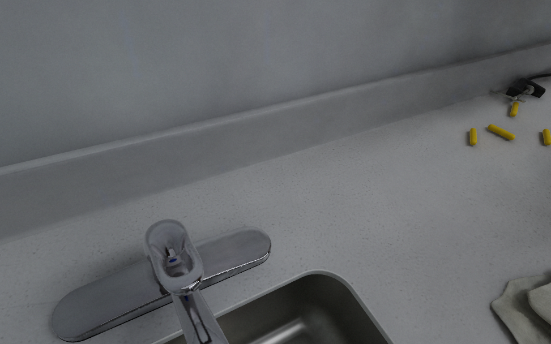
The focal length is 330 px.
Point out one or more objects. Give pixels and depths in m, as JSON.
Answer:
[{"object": "tap lever", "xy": [160, 243], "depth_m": 0.310}, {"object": "faucet", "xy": [131, 291], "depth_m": 0.362}]

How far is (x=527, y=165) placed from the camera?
61.3 centimetres

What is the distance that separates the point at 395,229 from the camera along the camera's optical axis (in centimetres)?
48.0

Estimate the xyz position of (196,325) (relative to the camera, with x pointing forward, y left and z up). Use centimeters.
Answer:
(24.6, 5.9, -11.4)

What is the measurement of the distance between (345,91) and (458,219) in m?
0.264

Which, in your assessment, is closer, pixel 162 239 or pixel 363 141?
pixel 162 239

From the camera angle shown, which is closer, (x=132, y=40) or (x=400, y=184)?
(x=132, y=40)

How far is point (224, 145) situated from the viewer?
1.619 ft

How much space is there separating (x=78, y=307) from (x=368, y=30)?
0.525 m

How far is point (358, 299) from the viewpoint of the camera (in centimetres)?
40.3

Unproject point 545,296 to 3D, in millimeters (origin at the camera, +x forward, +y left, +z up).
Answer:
(392, -314, -145)

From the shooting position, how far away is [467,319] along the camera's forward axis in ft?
1.284

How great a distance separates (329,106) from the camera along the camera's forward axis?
552 mm

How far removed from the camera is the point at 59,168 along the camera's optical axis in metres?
0.388

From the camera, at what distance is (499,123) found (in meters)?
0.710

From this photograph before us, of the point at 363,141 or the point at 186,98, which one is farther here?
the point at 363,141

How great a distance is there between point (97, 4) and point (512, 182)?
0.657 metres

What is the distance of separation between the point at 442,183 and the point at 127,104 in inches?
19.49
